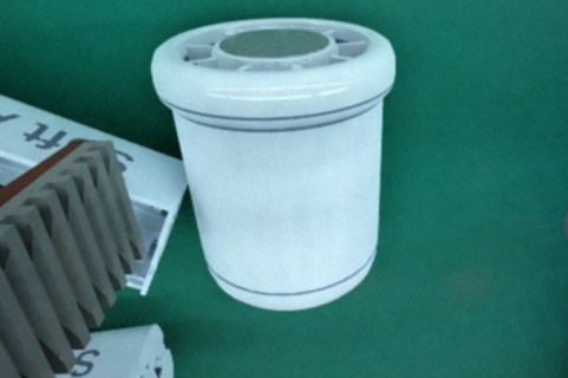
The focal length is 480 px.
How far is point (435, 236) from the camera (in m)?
0.18
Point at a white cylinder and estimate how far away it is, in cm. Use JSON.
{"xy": [293, 155], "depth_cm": 10.1}
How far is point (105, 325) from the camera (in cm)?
18.7
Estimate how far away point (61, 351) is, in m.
0.06
